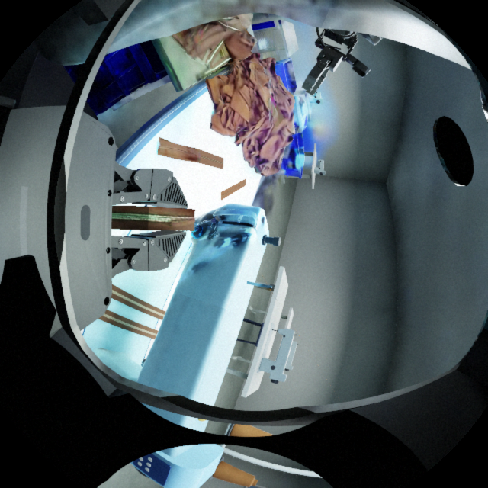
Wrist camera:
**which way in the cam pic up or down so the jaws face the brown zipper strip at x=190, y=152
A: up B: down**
A: up

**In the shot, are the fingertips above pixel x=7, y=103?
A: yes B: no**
B: no

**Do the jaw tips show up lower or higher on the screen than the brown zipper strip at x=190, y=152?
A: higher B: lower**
B: lower

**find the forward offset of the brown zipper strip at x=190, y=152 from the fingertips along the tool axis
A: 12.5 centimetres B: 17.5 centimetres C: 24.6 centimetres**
C: 24.6 centimetres

